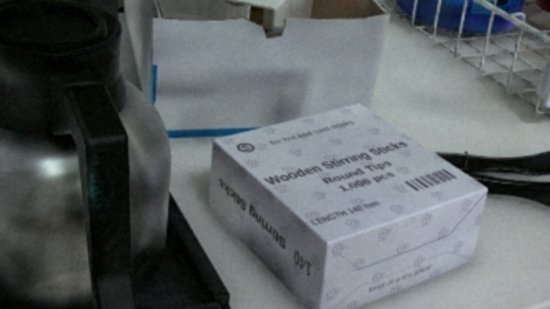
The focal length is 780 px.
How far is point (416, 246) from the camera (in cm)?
53.8
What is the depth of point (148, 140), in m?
0.48
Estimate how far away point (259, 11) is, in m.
1.01
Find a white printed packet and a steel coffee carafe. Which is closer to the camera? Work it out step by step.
White printed packet: at (374, 218), depth ≈ 51.5 cm
Steel coffee carafe: at (88, 197), depth ≈ 39.9 cm
Compare the depths: 39.9 < 51.5
Closer: steel coffee carafe
